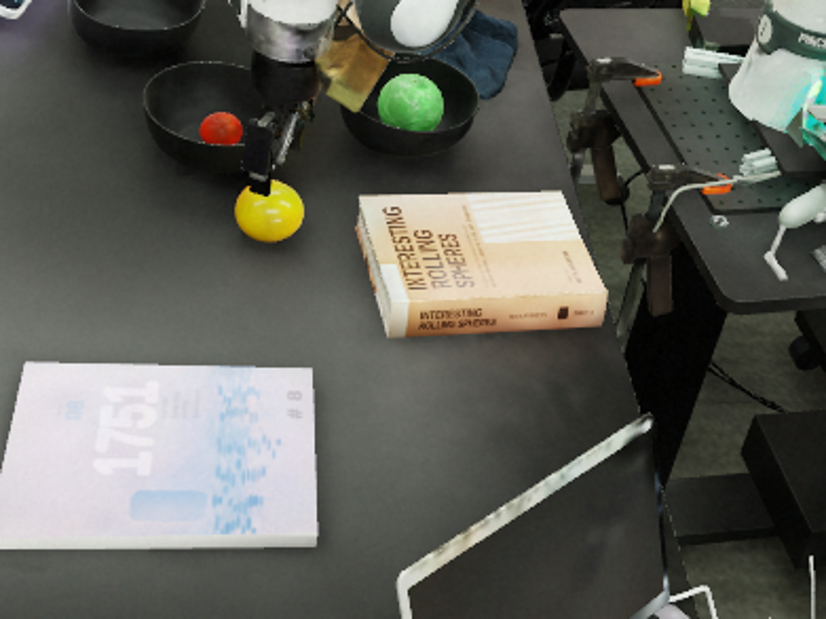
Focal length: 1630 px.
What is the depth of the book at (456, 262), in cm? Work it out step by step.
Actual size ≈ 25.0 cm
Opposite edges: (367, 268), (589, 255)
Apparent size = √((589 − 367)² + (268 − 255)²) = 222 px
Depth = focal length × actual size / apparent size = 1630 × 25.0 / 222 = 183.6 cm
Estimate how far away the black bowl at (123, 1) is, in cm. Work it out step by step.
Actual size ≈ 16.7 cm
Opposite edges: (68, 7), (204, 7)
Apparent size = 204 − 68 = 136 px
Depth = focal length × actual size / apparent size = 1630 × 16.7 / 136 = 200.2 cm
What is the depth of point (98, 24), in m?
1.963
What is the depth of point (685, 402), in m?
2.287
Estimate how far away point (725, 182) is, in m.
1.926
